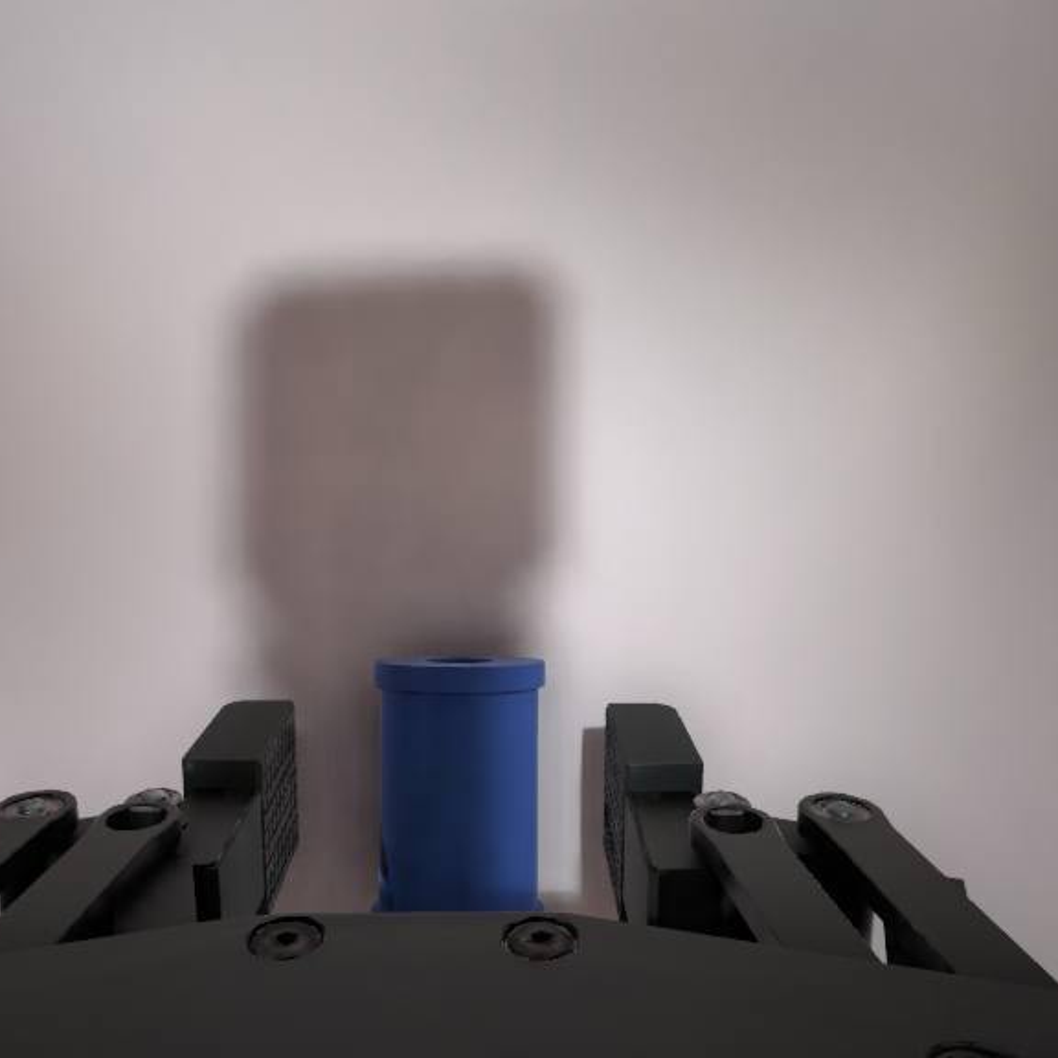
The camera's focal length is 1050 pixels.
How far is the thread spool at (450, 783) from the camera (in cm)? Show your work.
True span: about 2.0 cm
Opposite edges: (380, 783), (537, 785)
Apparent span = sqrt((537 - 380)^2 + (785 - 783)^2) = 157 px
Depth = focal length * true span / apparent span = 1050 * 2.0 / 157 = 13.4 cm
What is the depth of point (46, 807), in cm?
9.3
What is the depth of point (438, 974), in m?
0.062
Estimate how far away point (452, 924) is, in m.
0.067
